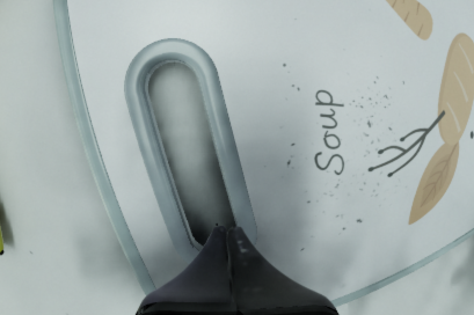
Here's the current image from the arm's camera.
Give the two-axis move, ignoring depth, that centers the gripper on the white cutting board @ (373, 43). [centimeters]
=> 7.6 cm right, 9.8 cm up.
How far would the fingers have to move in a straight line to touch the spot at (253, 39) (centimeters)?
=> 9.4 cm.
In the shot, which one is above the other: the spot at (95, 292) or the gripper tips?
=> The gripper tips.
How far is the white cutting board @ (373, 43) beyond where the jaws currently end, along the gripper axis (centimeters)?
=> 0.9 cm.
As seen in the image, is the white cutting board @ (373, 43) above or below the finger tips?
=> Above.
